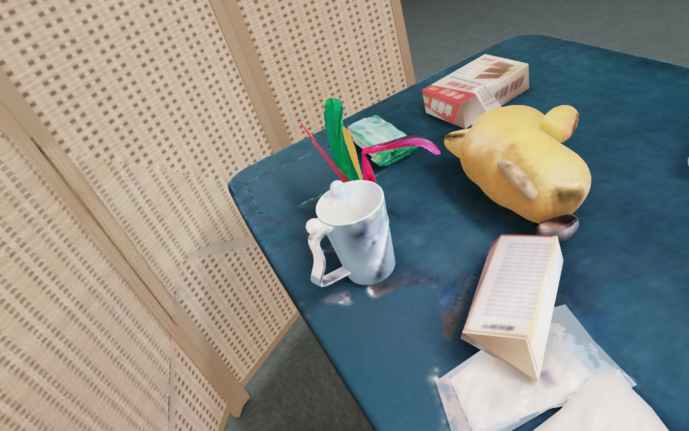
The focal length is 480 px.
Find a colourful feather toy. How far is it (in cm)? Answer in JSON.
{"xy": [353, 172], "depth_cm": 65.2}
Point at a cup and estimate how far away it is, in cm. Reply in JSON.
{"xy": [356, 224], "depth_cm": 51.5}
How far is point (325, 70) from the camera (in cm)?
133.2
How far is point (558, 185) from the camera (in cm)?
52.4
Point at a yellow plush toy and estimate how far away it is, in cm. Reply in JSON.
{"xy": [535, 176], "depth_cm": 53.4}
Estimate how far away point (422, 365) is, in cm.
48.4
